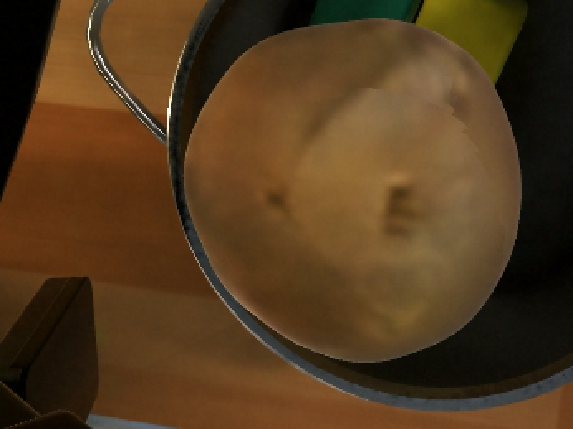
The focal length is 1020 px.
Input: width check, the round brown toy near <373, 141> vs 60 mm: is it wider
Yes or no?
Output: yes
